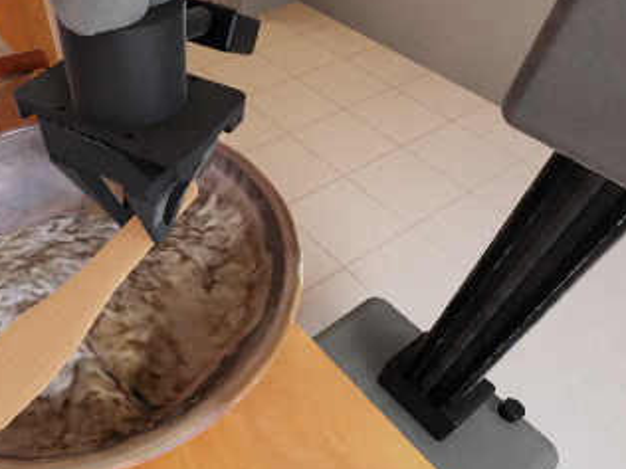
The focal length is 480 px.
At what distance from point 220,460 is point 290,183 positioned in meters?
1.438

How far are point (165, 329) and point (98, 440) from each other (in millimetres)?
94

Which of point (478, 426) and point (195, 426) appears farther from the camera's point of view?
point (478, 426)

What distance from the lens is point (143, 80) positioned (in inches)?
7.82

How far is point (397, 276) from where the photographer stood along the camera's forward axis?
58.96 inches

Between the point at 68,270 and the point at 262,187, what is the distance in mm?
161

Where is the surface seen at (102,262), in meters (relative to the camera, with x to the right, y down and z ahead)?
(-0.129, 0.017, 0.270)

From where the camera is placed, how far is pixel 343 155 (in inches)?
73.30

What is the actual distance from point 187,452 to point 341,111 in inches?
73.95

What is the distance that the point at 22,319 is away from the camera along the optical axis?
233 millimetres

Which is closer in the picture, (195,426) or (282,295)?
(195,426)

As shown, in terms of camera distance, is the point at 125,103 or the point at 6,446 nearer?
the point at 125,103

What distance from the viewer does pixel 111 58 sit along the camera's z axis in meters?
0.187

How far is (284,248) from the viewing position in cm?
33.5

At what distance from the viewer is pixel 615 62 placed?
1.311 feet

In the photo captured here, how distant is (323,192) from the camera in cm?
170.0

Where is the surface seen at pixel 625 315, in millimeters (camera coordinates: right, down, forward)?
(826, 231, 1546)
